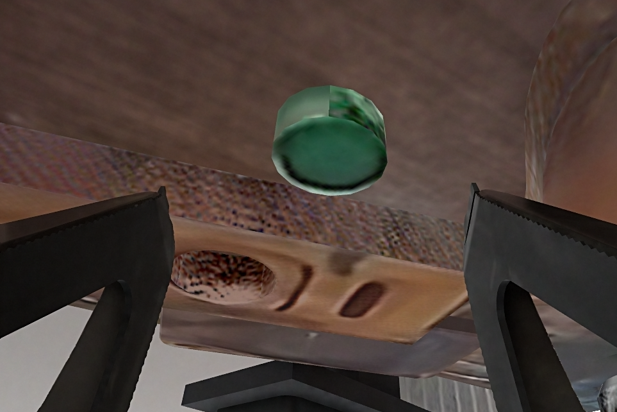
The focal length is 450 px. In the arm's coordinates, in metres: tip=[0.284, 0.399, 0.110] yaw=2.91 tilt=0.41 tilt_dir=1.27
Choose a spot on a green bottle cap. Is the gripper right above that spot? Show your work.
Green bottle cap: pixel (334, 138)
Where the gripper would land: (321, 123)
Gap right in the image ≈ 0.003 m
Gap up in the image ≈ -0.004 m
Image right, in the arm's axes = (cos(yaw), sin(yaw)) = (cos(2.91), sin(2.91)) = (-0.973, 0.230)
Image up, in the arm's axes = (-sin(yaw), cos(yaw)) = (-0.230, -0.973)
Move = gap right × image right + gap up × image up = 0.003 × (-0.973, 0.230) + (-0.004) × (-0.230, -0.973) = (-0.002, 0.005) m
New position = tip + move = (0.284, 0.399) + (-0.002, 0.005) = (0.282, 0.404) m
Distance to move = √((-0.002)² + 0.005²) = 0.005 m
Lined up (within 0.02 m)? 0.005 < 0.02, so yes
